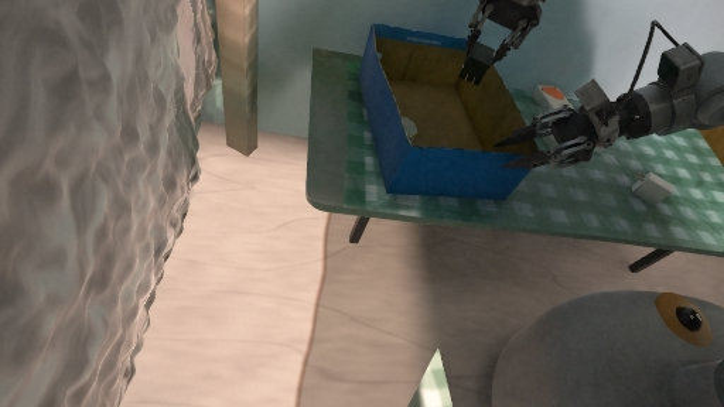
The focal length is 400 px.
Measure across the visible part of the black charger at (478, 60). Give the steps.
Real size ≈ 7.0 cm
Edges: (468, 81), (486, 45)
Apparent size = √((486 − 468)² + (81 − 45)²) = 40 px
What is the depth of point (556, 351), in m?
0.59
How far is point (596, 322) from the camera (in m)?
0.62
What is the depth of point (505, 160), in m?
0.62
